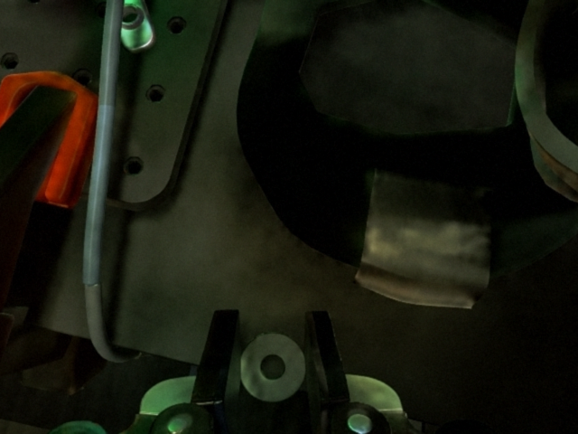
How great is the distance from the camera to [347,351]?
14.3 centimetres

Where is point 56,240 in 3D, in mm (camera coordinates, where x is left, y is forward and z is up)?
(79, 147, -8)

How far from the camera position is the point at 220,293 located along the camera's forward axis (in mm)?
145

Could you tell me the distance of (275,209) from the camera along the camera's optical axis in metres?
0.144

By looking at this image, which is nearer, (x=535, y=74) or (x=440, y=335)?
(x=535, y=74)

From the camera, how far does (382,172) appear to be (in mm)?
145

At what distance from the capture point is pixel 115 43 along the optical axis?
127 mm

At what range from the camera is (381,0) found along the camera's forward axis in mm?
165

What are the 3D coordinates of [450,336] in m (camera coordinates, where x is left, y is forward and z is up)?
(-0.052, 0.144, -0.039)

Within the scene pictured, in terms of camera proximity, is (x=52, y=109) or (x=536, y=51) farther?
(x=52, y=109)

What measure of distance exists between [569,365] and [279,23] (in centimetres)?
14.9

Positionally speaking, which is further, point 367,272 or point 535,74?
point 367,272

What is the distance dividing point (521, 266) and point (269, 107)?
0.316ft

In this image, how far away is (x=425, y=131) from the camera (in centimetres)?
15.6

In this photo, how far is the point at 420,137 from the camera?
149 millimetres

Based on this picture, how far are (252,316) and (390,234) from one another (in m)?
0.052
